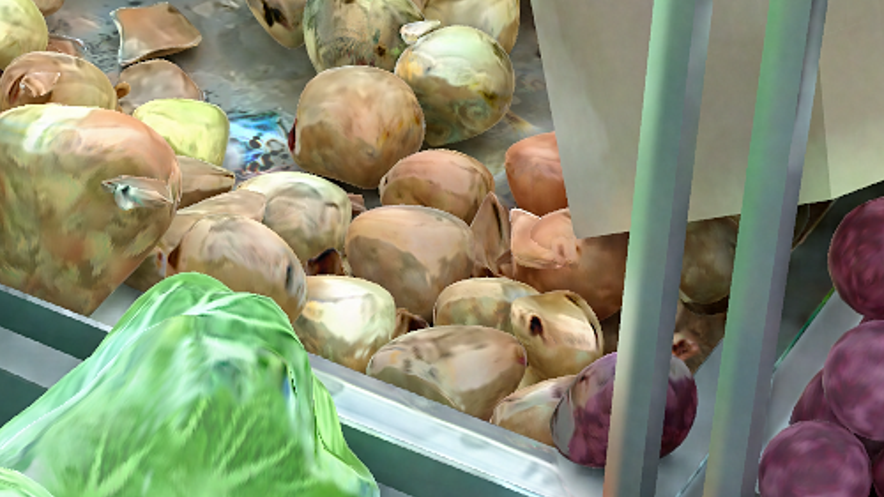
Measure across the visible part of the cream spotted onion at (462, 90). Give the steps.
Physical span ≈ 9.3 cm
Opposite edges: (431, 21), (482, 132)
Span in the image = √((482 - 431)² + (132 - 21)²) = 122 px
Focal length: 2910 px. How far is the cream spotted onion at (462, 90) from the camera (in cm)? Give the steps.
Depth = focal length · physical span / span in the image = 2910 · 9.3 / 122 = 221.8 cm
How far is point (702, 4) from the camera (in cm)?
157.9
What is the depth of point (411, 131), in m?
2.147
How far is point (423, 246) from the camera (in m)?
1.987
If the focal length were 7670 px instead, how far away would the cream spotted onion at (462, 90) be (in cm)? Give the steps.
Depth = focal length · physical span / span in the image = 7670 · 9.3 / 122 = 584.7 cm
